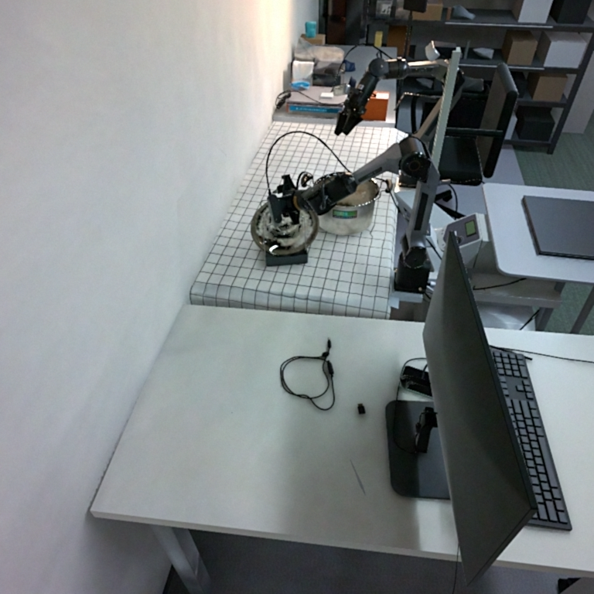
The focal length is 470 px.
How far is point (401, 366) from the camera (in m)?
1.20
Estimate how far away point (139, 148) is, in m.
1.02
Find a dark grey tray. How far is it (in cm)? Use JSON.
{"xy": [302, 260], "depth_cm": 148.1}
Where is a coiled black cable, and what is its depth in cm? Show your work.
Location: (324, 355)
Endpoints: (280, 378), (334, 373)
Span in the image = sqrt((334 - 280)^2 + (378 - 373)^2) = 54 px
Real span ≈ 13.4 cm
Distance = focal length * real span / span in the image = 470 * 13.4 / 54 = 116.6 cm
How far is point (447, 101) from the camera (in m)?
1.29
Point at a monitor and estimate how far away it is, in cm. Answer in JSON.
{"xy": [493, 485], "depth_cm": 63.4}
